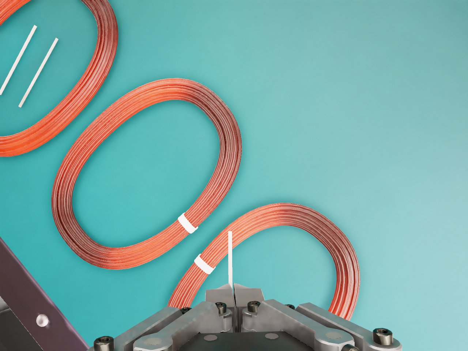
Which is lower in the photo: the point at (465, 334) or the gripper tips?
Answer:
the point at (465, 334)
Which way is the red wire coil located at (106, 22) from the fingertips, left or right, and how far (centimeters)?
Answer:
8.4 cm to the left
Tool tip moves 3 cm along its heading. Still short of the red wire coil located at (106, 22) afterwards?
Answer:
yes
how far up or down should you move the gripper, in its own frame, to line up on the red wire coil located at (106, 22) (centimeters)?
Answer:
16.7 cm up
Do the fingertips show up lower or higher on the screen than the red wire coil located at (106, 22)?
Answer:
lower
